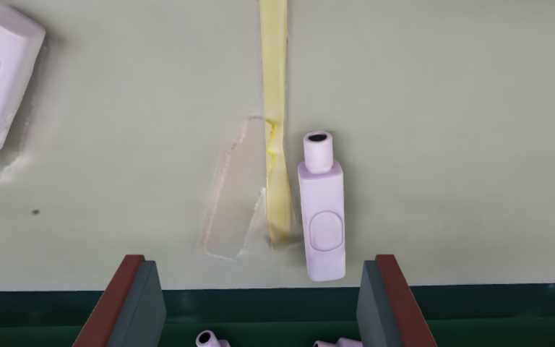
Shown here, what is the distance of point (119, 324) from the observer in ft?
0.256

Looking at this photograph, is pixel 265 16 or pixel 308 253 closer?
pixel 265 16

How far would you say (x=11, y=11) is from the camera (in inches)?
4.21

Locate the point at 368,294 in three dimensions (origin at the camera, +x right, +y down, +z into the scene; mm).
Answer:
(21, 27, 89)

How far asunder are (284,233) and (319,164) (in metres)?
0.039

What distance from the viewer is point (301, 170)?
0.128 metres

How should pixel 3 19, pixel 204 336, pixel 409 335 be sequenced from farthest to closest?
pixel 204 336 > pixel 3 19 > pixel 409 335

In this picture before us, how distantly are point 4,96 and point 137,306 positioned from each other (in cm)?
7.4

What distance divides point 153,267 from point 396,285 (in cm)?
5.5

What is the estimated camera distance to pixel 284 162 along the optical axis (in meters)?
0.134

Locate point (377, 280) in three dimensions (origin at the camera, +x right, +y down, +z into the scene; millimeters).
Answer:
(22, 24, 88)

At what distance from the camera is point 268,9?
10.9cm

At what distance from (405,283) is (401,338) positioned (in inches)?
0.55

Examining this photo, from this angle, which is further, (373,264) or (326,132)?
(326,132)

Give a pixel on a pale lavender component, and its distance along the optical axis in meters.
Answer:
(319,206), 0.128 meters

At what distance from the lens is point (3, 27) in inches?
3.94

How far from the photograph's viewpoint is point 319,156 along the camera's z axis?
0.121m

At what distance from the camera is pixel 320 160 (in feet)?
0.400

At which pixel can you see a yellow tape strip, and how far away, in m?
(280,231), 0.150 m
